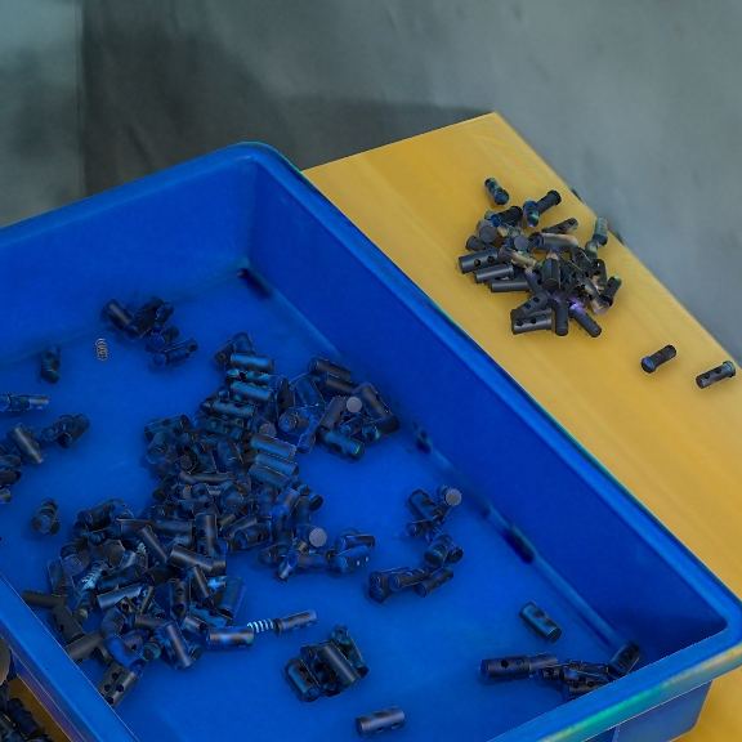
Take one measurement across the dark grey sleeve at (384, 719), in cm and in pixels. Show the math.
Real span ~ 2.0 cm
Opposite edges: (355, 728), (404, 714)
Span in the image = sqrt((404 - 355)**2 + (728 - 714)**2) = 51 px
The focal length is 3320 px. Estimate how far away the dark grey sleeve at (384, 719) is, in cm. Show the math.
Depth = focal length * real span / span in the image = 3320 * 2.0 / 51 = 130.2 cm
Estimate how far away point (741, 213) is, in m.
1.459
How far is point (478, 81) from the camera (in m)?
1.636
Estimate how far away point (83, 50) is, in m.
2.085
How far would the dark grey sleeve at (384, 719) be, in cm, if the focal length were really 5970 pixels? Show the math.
Depth = focal length * real span / span in the image = 5970 * 2.0 / 51 = 234.1 cm
